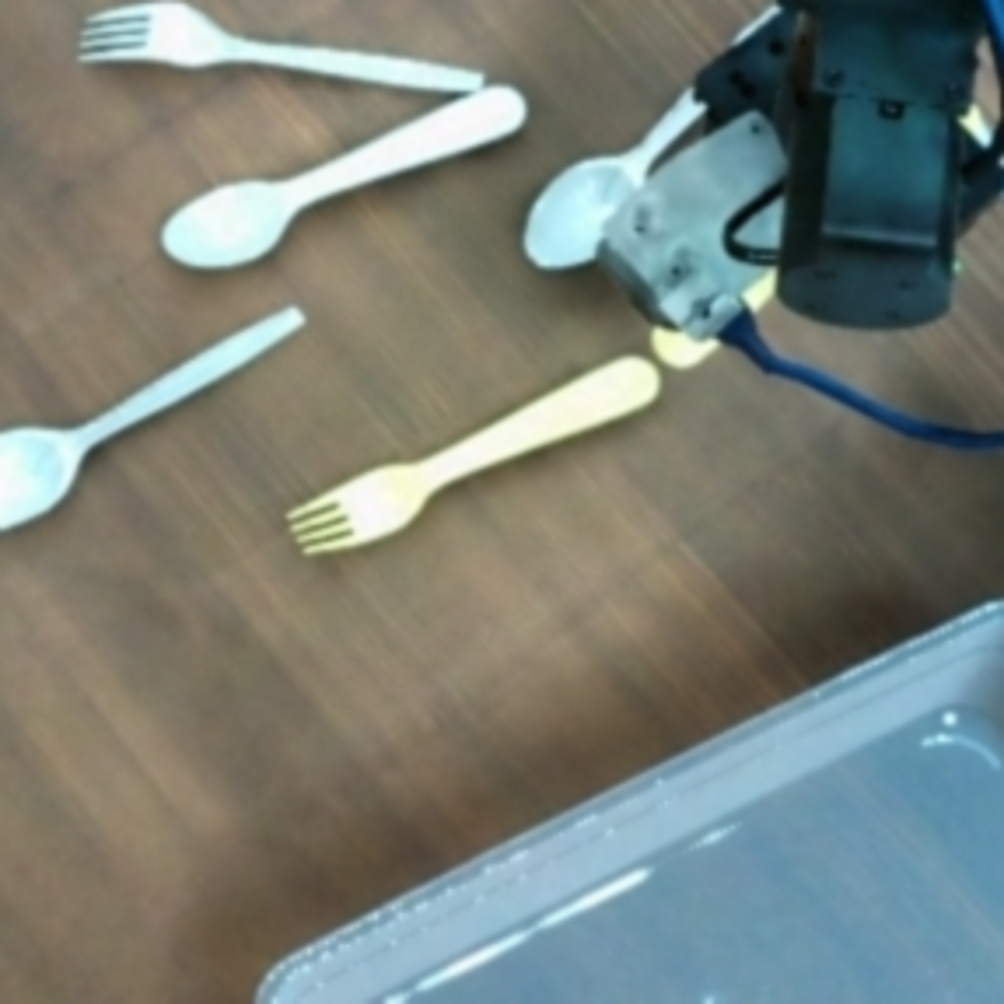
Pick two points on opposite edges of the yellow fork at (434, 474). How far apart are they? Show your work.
Real size: about 15.5 cm
Endpoints: (301, 542), (649, 367)
Size in the image = sqrt((649 - 301)^2 + (542 - 367)^2) = 390 px
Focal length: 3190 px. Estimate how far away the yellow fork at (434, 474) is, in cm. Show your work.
Depth = focal length * real size / size in the image = 3190 * 15.5 / 390 = 126.8 cm
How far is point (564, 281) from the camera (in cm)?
128.0
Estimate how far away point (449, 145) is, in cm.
129.2
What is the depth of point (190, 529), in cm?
123.5
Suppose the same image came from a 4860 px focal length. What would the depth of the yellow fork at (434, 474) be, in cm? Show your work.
Depth = focal length * real size / size in the image = 4860 * 15.5 / 390 = 193.2 cm
